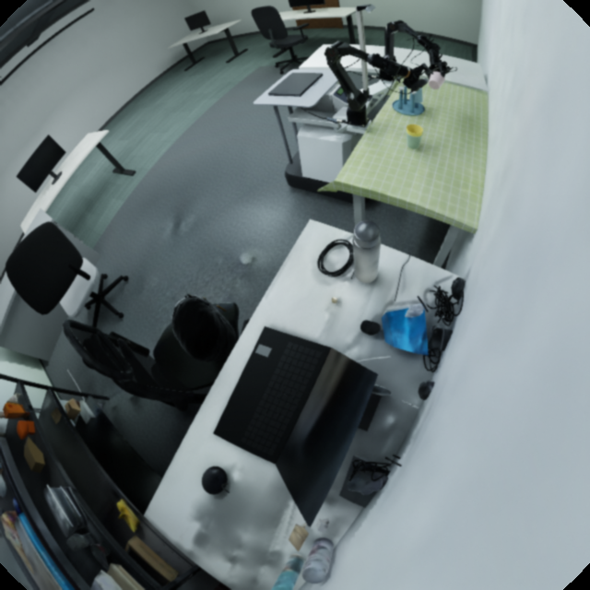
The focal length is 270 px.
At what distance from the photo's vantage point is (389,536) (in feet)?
1.137

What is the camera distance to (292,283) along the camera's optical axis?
947 mm

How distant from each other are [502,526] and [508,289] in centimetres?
40.4

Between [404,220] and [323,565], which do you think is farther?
[404,220]

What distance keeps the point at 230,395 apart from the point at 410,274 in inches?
28.54

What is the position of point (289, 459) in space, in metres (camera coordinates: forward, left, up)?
(0.682, 0.014, -0.465)

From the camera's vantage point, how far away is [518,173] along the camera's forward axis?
0.469m

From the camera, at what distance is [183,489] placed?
2.467ft

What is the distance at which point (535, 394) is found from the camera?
204mm

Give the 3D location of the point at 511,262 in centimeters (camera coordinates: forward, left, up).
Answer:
(42.4, -42.8, 6.5)

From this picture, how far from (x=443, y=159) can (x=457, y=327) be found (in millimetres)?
791

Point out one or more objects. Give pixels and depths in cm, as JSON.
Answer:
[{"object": "blue cup stand", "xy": [414, 110], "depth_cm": 115.9}, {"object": "open laptop", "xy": [303, 411], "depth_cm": 76.2}, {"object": "whitish cylindrical container", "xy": [319, 549], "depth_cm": 53.4}, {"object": "steel flask", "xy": [365, 274], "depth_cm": 82.3}, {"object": "teal cylindrical container", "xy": [291, 566], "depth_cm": 52.2}]

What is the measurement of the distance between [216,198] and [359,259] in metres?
1.894

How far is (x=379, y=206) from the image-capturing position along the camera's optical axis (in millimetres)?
1850

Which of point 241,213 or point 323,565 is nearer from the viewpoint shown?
point 323,565

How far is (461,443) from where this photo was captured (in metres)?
0.330

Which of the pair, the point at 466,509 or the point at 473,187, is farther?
the point at 473,187

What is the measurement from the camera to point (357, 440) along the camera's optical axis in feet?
2.351
